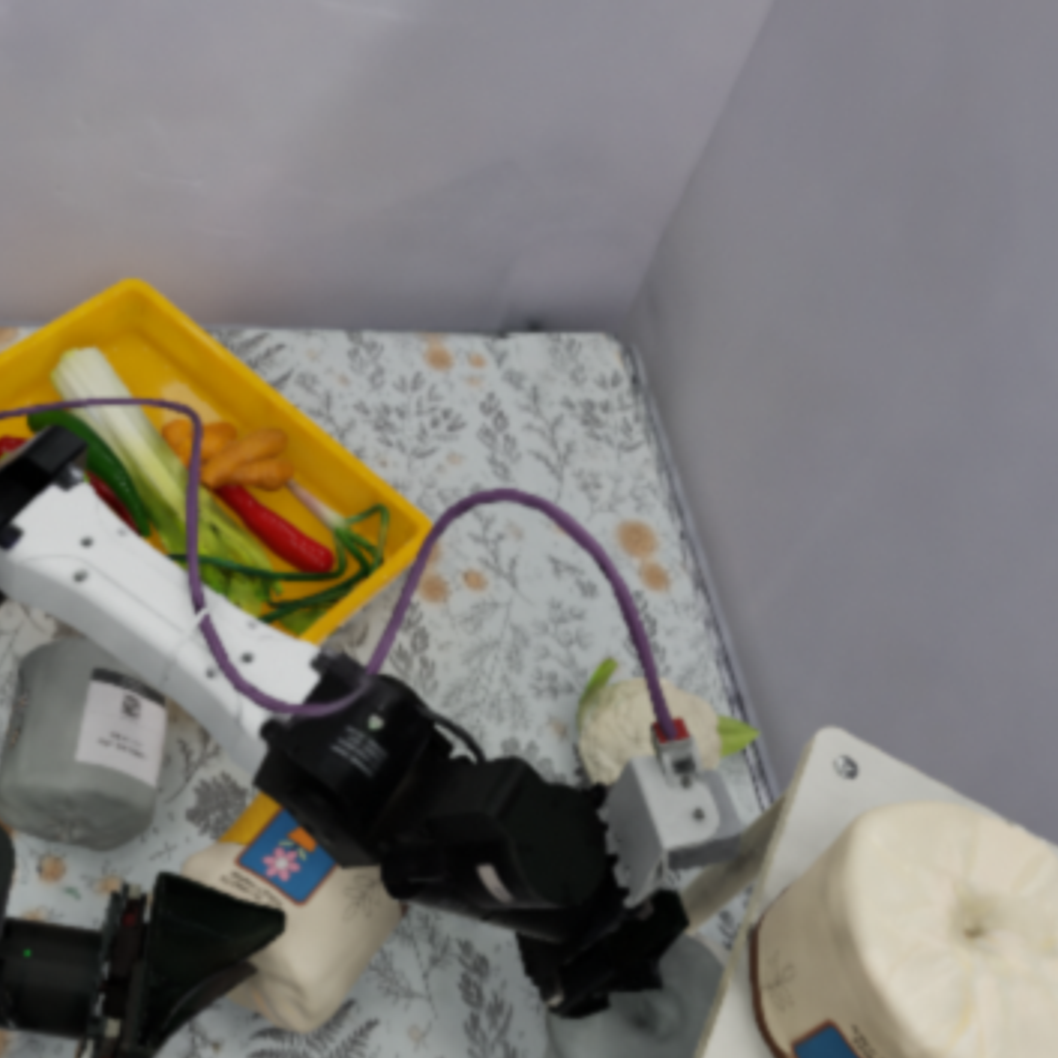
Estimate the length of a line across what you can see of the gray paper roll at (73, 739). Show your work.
Physical span ≈ 10.9 cm
Opposite edges: (9, 726), (164, 759)
Apparent span = sqrt((164 - 9)^2 + (759 - 726)^2) = 158 px
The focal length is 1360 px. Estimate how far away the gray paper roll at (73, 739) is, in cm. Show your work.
Depth = focal length * physical span / apparent span = 1360 * 10.9 / 158 = 93.8 cm
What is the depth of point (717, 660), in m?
1.175
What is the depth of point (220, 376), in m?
1.202
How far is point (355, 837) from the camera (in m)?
0.676
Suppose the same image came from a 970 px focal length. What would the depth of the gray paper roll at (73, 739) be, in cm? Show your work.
Depth = focal length * physical span / apparent span = 970 * 10.9 / 158 = 66.9 cm
